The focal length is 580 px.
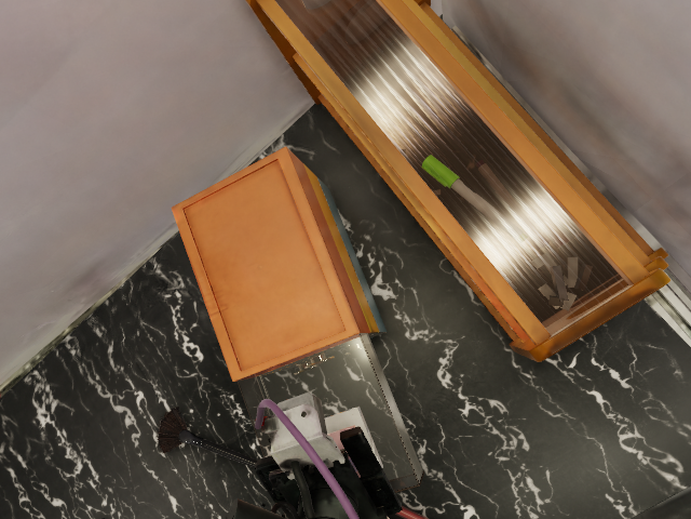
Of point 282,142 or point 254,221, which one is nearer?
point 254,221

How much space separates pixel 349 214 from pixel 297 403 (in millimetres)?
415

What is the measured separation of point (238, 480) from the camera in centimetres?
87.3

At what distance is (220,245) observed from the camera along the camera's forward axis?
69.0 cm

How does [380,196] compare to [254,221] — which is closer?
[254,221]

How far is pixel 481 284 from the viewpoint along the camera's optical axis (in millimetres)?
685

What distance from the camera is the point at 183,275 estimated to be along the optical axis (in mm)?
932

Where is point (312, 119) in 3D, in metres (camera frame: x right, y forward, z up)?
(-0.058, 0.920, 0.211)

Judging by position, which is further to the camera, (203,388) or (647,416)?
(203,388)

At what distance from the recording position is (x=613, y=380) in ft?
2.626

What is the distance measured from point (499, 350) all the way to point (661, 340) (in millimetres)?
180

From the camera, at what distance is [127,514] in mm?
901

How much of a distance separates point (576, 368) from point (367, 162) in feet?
1.293

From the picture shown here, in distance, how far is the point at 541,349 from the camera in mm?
527

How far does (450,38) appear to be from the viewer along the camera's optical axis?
86.4 cm

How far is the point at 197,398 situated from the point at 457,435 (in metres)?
0.398

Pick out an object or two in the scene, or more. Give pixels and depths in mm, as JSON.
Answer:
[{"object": "drawer box", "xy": [276, 281], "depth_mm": 671}, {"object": "black makeup brush", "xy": [173, 427], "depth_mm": 894}, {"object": "orange wooden shelf", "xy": [371, 69], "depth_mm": 606}]

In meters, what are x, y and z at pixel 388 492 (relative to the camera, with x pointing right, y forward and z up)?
(0.039, 0.567, -0.229)
